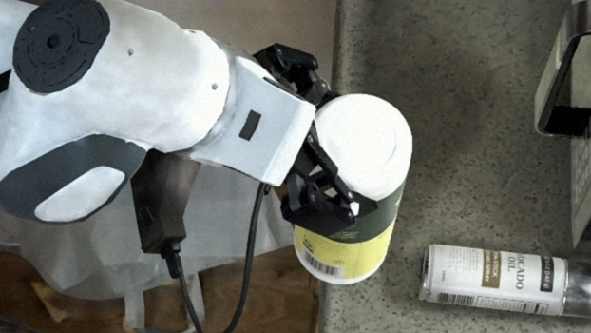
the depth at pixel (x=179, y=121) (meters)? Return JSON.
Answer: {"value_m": 1.17}
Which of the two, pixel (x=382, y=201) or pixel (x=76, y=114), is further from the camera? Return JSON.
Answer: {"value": "pixel (x=382, y=201)"}
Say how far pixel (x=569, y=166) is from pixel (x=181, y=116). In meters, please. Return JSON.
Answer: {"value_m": 0.59}
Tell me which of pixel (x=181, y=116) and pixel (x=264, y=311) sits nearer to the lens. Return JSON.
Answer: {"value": "pixel (x=181, y=116)"}
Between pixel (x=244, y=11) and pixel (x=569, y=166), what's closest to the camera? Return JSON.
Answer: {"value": "pixel (x=569, y=166)"}
